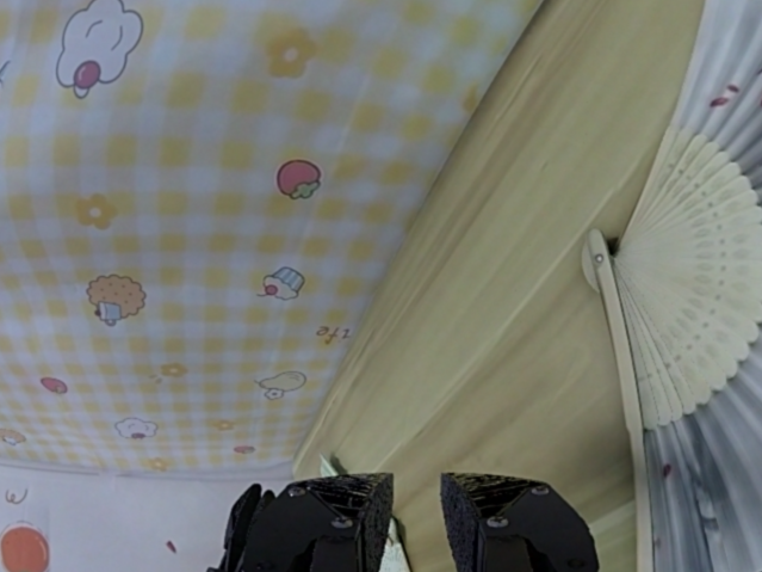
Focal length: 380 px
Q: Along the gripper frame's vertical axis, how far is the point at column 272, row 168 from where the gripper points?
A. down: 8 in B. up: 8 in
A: B. up: 8 in
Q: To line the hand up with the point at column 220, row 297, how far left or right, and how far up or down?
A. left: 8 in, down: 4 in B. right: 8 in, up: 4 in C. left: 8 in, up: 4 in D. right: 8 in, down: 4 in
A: C. left: 8 in, up: 4 in
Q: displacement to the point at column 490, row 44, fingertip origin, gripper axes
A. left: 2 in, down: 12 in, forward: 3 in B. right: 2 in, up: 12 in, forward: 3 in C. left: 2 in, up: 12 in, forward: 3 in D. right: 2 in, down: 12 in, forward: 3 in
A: B. right: 2 in, up: 12 in, forward: 3 in
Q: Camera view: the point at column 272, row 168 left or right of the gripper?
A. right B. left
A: B. left
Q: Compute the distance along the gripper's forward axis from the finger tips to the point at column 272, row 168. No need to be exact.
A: 4 in
